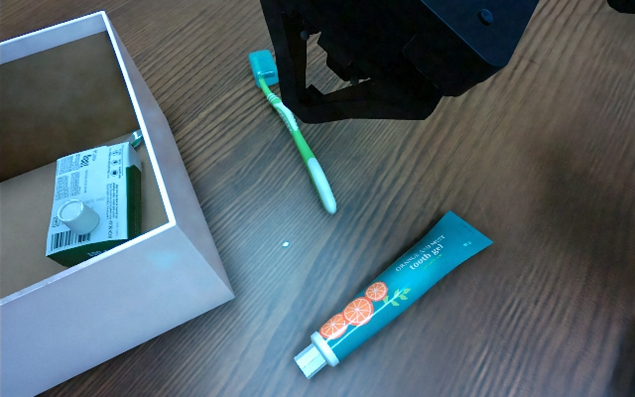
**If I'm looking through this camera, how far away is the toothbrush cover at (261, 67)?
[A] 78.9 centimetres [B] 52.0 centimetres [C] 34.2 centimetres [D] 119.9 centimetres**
C

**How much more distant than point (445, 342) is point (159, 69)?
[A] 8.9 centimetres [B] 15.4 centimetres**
B

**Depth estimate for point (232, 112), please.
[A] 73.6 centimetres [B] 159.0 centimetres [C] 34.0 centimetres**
C

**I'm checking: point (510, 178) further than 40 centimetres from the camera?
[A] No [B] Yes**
A

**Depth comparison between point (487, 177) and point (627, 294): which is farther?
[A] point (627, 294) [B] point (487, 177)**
B

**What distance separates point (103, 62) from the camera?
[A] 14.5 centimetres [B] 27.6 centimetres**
B

